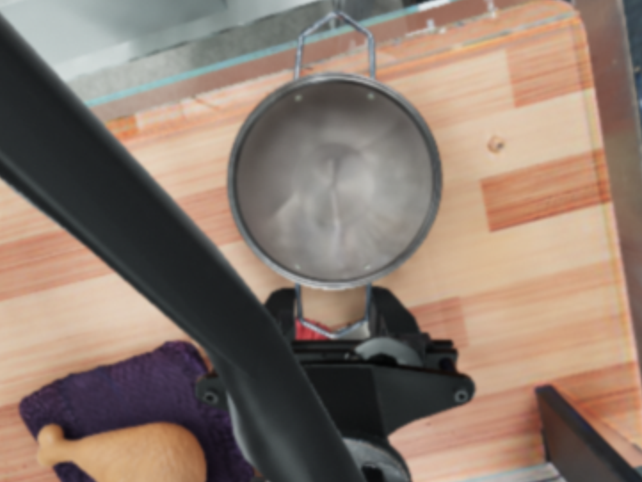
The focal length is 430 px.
**What distance is the metal pan at (315, 205) from the camera at? (Unit: millimetres) Answer in JSON.**
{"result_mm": 230}

**What distance is the spot at (593, 257) from the camera at? (Unit: millimetres) Answer in JSON.**
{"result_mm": 236}

**What distance is the chicken drumstick at (168, 461) from the camera at? (Unit: millimetres) Answer in JSON.**
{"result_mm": 212}

**What distance is the spot at (79, 349) from the camera at? (Unit: millimetres) Answer in JSON.**
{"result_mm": 248}

**What distance is the spot at (379, 47) from the camera at? (Unit: millimetres) Answer in JSON.**
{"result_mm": 226}

